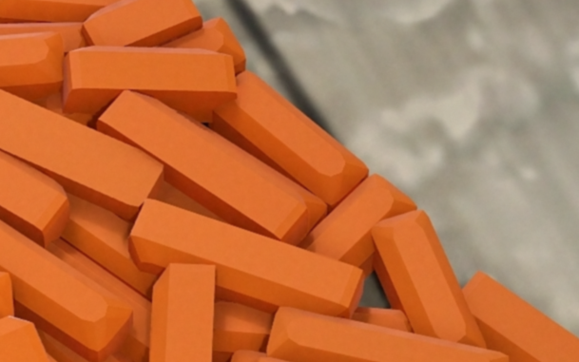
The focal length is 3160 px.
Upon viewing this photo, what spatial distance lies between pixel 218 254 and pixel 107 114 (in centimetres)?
2.4

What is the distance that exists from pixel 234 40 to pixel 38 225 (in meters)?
0.039

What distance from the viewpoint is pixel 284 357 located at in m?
0.375

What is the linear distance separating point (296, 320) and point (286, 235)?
0.012 m

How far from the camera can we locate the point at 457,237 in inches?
15.62

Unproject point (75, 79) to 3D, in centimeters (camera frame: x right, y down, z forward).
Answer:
(-2.6, -1.3, 39.0)

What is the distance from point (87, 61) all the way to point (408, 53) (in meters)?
0.044

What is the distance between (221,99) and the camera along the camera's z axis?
0.396 meters

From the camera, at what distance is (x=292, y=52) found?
40.9 cm

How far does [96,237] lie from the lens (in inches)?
15.19

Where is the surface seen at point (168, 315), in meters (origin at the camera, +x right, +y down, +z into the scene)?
(-0.014, 0.016, 0.375)

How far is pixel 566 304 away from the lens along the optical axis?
393 millimetres

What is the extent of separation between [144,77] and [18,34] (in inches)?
0.69

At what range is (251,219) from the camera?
15.06 inches

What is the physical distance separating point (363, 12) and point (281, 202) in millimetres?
40

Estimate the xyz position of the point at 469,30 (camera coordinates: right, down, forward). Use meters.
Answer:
(0.023, -0.019, 0.412)

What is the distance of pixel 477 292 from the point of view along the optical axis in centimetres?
38.4

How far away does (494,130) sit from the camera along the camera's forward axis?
40.5 centimetres
